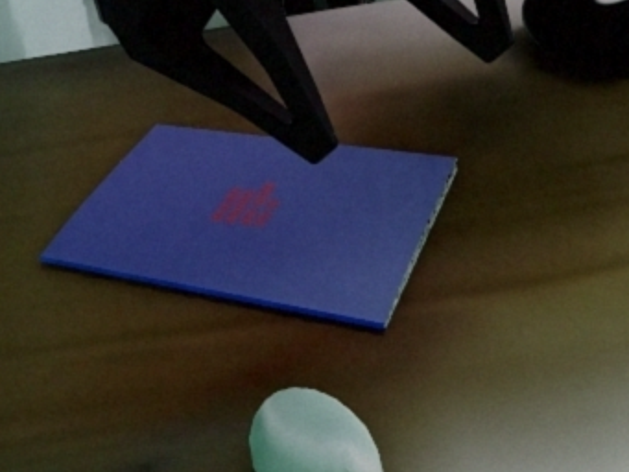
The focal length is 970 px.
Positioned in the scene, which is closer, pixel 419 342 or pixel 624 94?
pixel 419 342

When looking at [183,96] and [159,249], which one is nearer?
[159,249]

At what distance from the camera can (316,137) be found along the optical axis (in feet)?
0.982

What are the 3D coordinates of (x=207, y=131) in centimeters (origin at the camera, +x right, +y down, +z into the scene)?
(-7.3, -7.1, 65.0)

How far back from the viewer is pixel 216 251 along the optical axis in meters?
0.545

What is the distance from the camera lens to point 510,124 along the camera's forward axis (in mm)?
639

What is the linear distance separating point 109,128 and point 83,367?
9.61 inches

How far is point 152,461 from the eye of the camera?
43.8cm

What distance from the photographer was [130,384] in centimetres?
47.8

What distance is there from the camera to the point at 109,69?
2.493ft

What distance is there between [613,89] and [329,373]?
31.6 cm

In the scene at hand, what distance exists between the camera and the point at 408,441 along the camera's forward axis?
43.7 cm

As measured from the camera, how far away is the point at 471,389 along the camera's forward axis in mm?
458

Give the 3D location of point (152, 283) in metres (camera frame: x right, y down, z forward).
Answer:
(-0.091, 0.026, 0.537)

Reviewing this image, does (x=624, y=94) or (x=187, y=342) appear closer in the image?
(x=187, y=342)

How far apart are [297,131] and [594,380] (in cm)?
22.6

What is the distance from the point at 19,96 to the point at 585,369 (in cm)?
47.9
